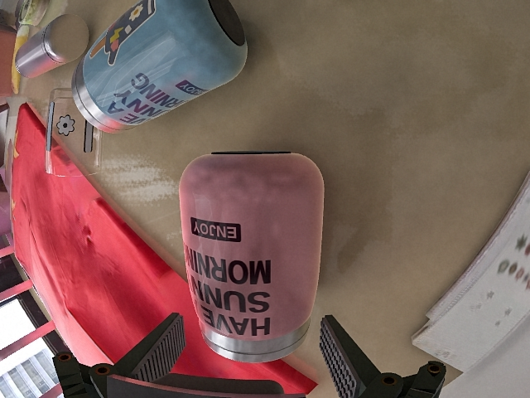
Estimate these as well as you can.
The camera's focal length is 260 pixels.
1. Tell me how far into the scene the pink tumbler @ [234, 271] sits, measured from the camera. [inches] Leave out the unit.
4.7
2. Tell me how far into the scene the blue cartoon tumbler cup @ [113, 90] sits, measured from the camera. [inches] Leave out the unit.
5.3
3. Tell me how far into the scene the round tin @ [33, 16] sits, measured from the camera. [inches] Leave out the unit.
10.3
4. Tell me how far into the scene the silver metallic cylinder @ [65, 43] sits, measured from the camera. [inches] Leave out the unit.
8.0
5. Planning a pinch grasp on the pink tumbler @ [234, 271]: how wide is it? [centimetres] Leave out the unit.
7.4
